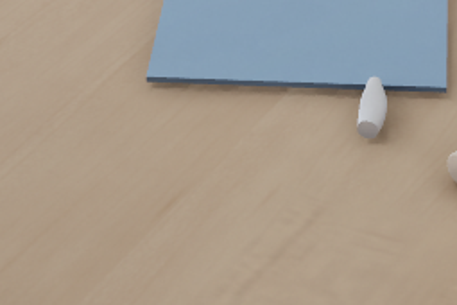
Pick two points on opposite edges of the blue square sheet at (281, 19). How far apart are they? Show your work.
Actual size ≈ 7.6 cm
Edge pixels: (161, 15), (446, 25)
Size in the image = sqrt((446 - 161)^2 + (25 - 15)^2) = 285 px
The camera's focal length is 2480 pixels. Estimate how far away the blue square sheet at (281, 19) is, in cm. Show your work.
Distance from the camera = focal length * actual size / size in the image = 2480 * 7.6 / 285 = 66.1 cm
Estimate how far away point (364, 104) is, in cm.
61.3
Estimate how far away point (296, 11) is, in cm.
66.2
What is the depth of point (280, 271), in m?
0.554
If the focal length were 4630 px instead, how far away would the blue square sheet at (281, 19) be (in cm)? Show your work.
Distance from the camera = focal length * actual size / size in the image = 4630 * 7.6 / 285 = 123.5 cm
